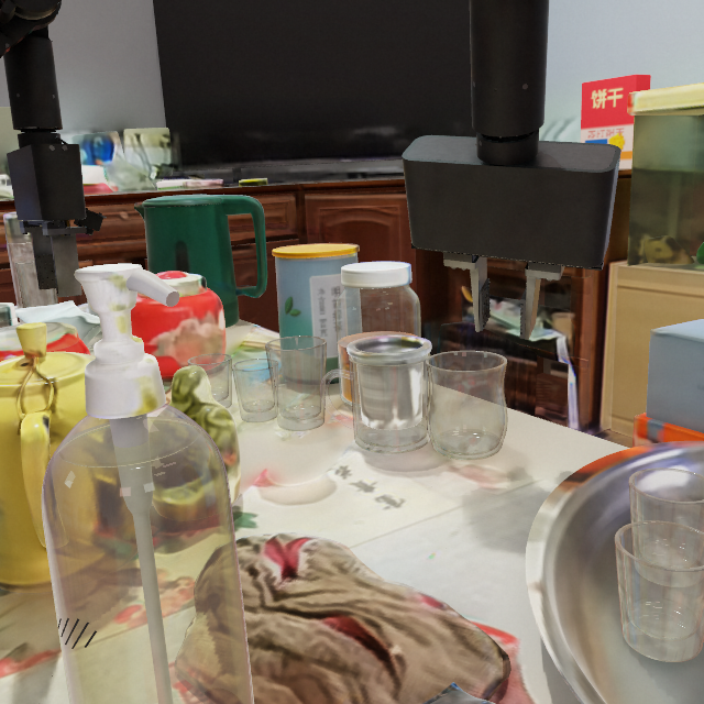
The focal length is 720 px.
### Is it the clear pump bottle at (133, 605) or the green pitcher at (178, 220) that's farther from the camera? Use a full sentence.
Out of the clear pump bottle at (133, 605) and the green pitcher at (178, 220), the one further from the camera is the green pitcher.

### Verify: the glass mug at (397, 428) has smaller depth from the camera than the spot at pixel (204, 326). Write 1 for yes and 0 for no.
1

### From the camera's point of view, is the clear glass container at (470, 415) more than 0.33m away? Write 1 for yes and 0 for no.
1

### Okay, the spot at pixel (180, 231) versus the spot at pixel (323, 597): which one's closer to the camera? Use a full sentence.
Of the spot at pixel (180, 231) and the spot at pixel (323, 597), the camera is closer to the spot at pixel (323, 597).

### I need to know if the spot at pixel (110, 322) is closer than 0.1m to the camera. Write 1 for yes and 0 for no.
0

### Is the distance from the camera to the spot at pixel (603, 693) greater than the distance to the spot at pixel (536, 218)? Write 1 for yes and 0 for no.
0

